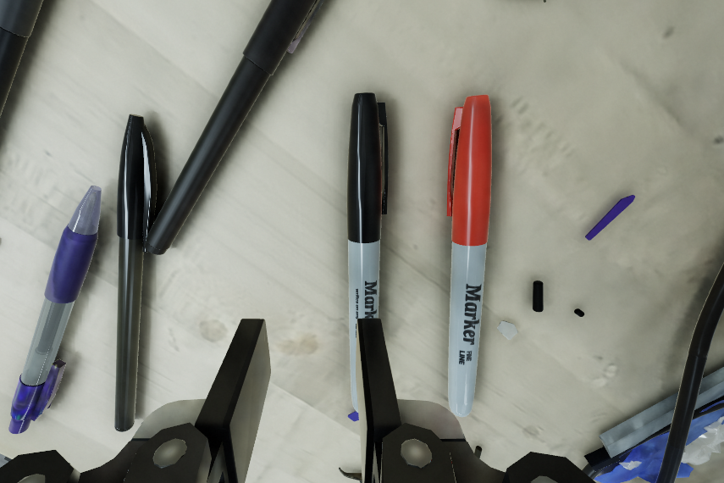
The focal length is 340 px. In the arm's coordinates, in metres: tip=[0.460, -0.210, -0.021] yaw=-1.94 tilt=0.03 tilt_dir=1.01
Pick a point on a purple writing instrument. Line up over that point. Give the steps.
Purple writing instrument: at (72, 264)
Spot straight below the gripper: (322, 280)
Gap right in the image ≈ -0.096 m
Gap up in the image ≈ 0.011 m
Image right, in the arm's axes = (cos(yaw), sin(yaw)) = (cos(-1.94), sin(-1.94)) = (-0.361, -0.933)
Image up, in the arm's axes = (-sin(yaw), cos(yaw)) = (0.933, -0.361)
Move = gap right × image right + gap up × image up = -0.096 × (-0.361, -0.933) + 0.011 × (0.933, -0.361) = (0.045, 0.086) m
New position = tip + move = (0.460, -0.210) + (0.045, 0.086) = (0.505, -0.124) m
Length of the move = √(0.045² + 0.086²) = 0.097 m
Already lined up (within 0.02 m)? 0.097 ≥ 0.02, so no
